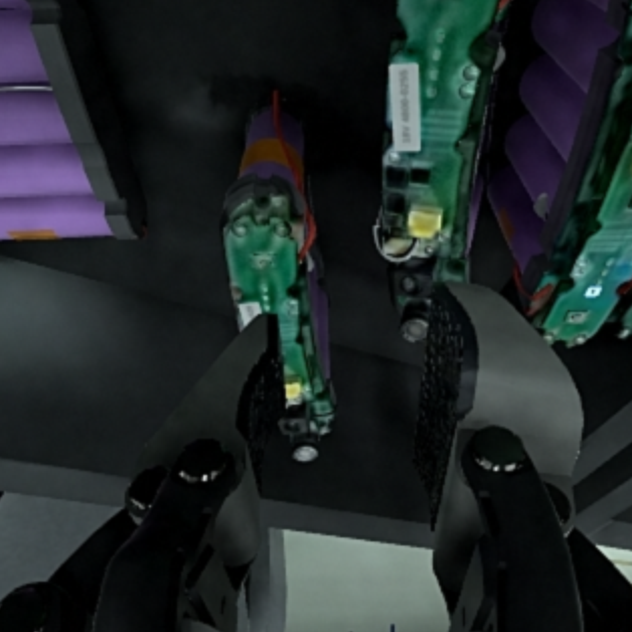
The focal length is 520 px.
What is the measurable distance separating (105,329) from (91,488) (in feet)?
0.245

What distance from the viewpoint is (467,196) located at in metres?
0.141

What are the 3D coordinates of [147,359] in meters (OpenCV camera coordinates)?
(-0.079, 0.020, 0.250)

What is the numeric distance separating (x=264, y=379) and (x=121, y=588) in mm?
52

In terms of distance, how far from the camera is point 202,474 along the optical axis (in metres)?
0.081

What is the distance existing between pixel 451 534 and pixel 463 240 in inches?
3.45

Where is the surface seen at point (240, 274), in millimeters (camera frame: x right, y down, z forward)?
(-21, -12, 152)

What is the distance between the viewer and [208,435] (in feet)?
0.320

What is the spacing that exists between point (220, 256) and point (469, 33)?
174mm

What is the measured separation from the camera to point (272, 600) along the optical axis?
0.368 m

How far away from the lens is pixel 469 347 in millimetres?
85

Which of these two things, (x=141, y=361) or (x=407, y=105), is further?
(x=141, y=361)

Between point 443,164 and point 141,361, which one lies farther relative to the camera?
point 141,361

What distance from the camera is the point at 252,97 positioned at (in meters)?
0.206

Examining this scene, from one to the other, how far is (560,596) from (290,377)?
12.9 centimetres

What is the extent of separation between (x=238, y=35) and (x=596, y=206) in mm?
137

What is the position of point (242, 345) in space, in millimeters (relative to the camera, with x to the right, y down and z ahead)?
(-16, 6, 114)

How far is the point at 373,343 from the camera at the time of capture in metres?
0.303

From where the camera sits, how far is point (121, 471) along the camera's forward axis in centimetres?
20.9

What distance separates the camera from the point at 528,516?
0.220 ft
